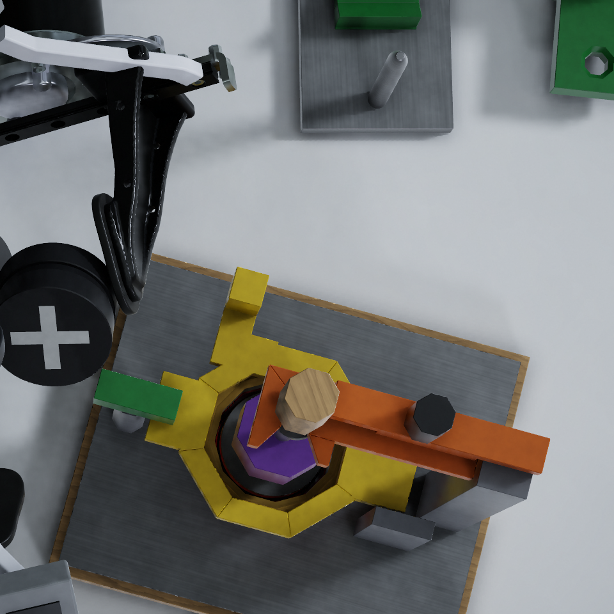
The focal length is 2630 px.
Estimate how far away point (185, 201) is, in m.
1.208
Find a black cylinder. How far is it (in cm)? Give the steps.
Pixel: (37, 300)
Endpoints: (44, 385), (61, 243)
Span in the image = sqrt((61 - 44)**2 + (385 - 243)**2) = 143 px
Physical span ~ 5.6 cm
Depth = focal length * physical span / span in the image = 2630 * 5.6 / 143 = 103.0 cm
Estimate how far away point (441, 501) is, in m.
1.094
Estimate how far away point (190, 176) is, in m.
1.210
